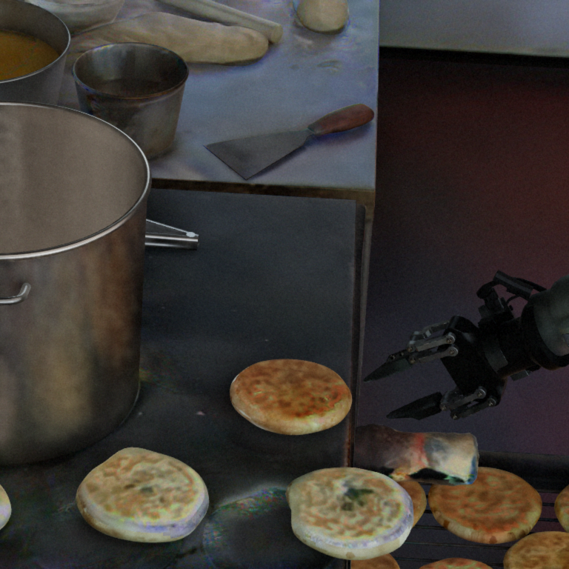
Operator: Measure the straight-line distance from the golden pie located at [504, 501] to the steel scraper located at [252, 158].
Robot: My estimate is 0.54 meters.
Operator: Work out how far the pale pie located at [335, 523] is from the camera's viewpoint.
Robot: 2.15 meters from the camera.
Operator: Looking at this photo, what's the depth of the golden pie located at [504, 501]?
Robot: 2.53 meters from the camera.
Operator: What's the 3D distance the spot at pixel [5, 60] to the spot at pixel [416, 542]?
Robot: It comes to 0.83 meters.
